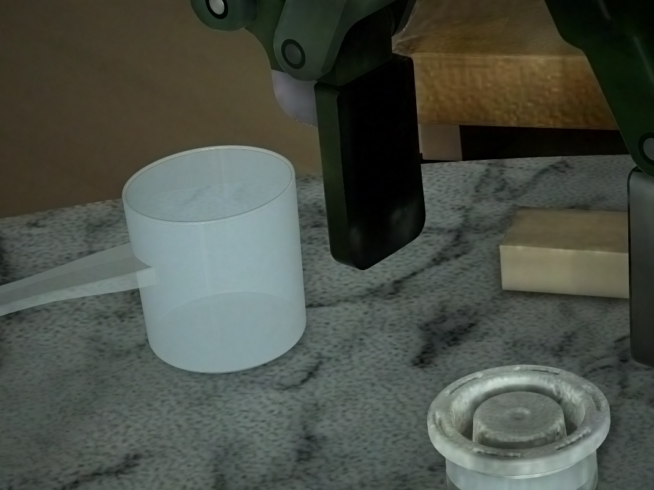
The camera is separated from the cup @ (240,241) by 58.2 centimeters.
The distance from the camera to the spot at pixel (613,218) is 63.0 centimeters.
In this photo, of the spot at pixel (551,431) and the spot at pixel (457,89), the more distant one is the spot at pixel (457,89).
